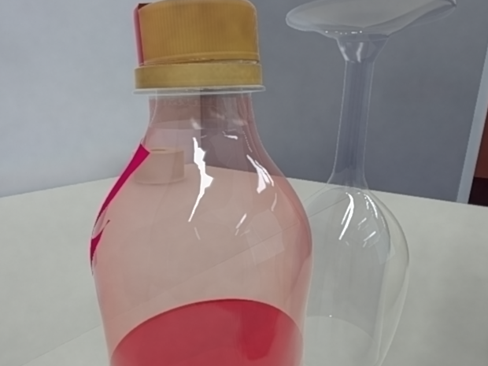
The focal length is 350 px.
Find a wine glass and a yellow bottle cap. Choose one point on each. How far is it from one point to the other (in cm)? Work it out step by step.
Wine glass: pixel (356, 314), depth ≈ 16.2 cm
Yellow bottle cap: pixel (198, 15), depth ≈ 7.0 cm
Offset in the image plane ≈ 11.0 cm
Depth offset = 16.2 - 7.0 = 9.2 cm
Straight-line distance = √(offset in the image plane² + depth offset²) = √(11.0² + 9.2²) = 14.3 cm
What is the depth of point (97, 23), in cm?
61.0
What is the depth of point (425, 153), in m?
0.605
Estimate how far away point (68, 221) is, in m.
0.422
